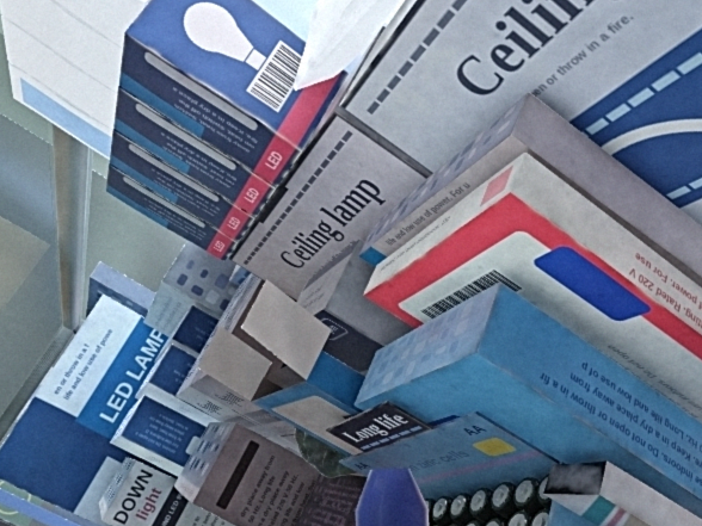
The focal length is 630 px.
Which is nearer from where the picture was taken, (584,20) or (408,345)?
(584,20)

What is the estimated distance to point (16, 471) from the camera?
0.651 meters

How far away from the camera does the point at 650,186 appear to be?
0.210 m

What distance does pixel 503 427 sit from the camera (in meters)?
0.220

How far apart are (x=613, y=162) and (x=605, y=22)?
48 millimetres

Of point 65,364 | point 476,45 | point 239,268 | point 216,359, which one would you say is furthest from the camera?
point 65,364

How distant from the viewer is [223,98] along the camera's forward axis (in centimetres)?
26.5

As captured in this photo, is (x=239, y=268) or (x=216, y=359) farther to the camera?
(x=239, y=268)

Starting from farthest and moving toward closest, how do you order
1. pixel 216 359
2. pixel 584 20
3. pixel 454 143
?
pixel 216 359
pixel 454 143
pixel 584 20

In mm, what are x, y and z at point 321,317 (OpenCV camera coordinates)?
(-13, 26, 288)

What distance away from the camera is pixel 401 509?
0.284ft

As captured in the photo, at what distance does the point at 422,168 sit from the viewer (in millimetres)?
260

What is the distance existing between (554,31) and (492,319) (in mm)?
84

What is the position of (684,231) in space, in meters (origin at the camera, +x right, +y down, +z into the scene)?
(0.111, -0.010, 0.210)

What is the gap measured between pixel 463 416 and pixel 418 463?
5.8 cm

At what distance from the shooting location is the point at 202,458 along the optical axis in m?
0.470

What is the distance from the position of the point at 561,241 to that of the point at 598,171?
0.030 metres

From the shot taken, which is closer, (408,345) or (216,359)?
(408,345)

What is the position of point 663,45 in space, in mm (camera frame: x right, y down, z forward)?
(83, -57, 174)

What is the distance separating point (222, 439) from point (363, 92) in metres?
0.294

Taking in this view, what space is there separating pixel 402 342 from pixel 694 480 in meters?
0.114

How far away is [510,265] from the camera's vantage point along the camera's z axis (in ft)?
0.686

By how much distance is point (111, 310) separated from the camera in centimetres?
73.9
